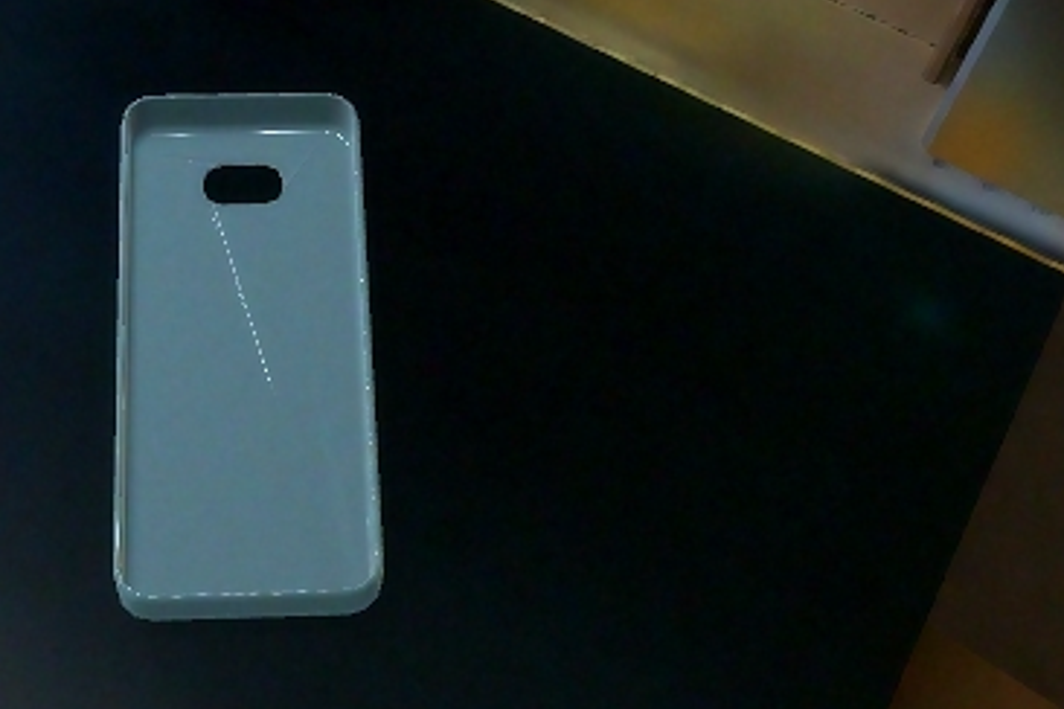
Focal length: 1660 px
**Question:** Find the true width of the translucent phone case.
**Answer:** 0.06 m

